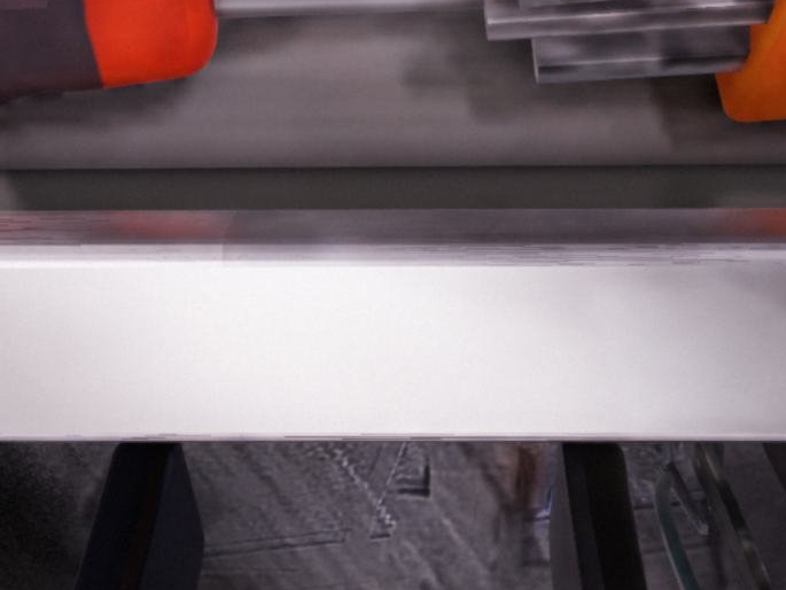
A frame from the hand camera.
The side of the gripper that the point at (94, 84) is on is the left.
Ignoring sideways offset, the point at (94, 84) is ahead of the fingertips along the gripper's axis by 0.7 inches.
